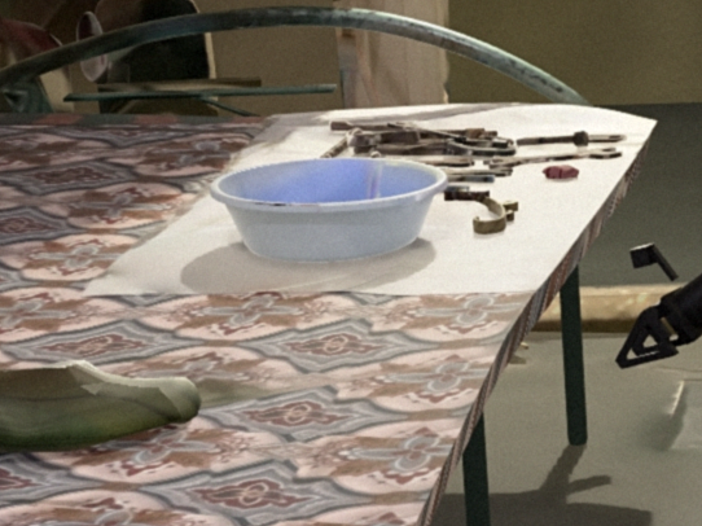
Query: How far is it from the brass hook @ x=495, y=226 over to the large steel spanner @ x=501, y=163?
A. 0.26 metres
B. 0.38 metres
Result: B
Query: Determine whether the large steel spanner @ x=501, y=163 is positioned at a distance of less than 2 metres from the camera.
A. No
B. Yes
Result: A
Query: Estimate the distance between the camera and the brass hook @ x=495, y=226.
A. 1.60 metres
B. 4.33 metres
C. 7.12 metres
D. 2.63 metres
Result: B
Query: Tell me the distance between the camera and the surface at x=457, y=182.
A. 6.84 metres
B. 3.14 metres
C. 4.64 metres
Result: C
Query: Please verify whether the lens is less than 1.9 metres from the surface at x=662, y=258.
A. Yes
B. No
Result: B
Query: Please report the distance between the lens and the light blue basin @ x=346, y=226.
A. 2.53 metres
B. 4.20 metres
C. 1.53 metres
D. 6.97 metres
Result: B
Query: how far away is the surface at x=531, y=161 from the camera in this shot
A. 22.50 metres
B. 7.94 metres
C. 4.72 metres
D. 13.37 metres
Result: C
